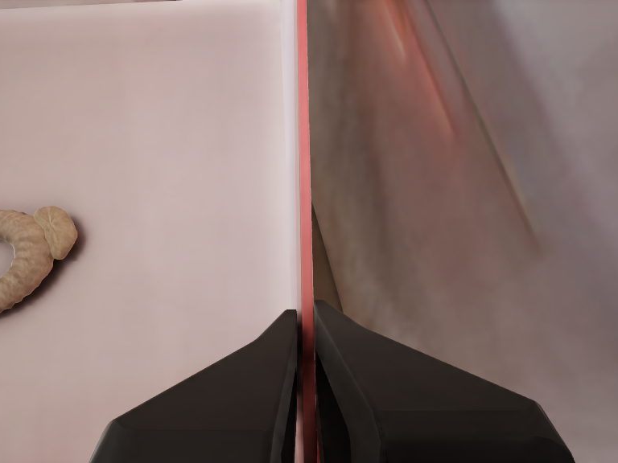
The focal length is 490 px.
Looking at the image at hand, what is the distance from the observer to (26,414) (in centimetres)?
21.2

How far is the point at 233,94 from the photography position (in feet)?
0.928

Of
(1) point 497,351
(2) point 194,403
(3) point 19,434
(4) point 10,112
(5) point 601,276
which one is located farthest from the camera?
(4) point 10,112

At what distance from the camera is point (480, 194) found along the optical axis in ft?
0.744

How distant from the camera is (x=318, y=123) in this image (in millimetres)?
585

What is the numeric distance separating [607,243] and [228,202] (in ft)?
0.553

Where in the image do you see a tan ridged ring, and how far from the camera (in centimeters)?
[45, 224], 22.9 centimeters

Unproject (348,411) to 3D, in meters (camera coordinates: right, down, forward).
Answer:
(0.005, 0.025, 0.069)

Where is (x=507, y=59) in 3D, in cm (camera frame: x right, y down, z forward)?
(7.3, -6.3, 18.3)

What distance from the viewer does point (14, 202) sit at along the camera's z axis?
0.252 meters

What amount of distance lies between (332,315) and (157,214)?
0.565ft

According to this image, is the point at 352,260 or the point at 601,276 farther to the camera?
the point at 352,260

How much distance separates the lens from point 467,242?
251 mm

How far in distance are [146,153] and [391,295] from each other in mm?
248

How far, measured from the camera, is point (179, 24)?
30.3 cm

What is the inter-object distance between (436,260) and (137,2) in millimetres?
249

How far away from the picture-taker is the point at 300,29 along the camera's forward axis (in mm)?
152

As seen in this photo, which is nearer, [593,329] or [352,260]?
[593,329]
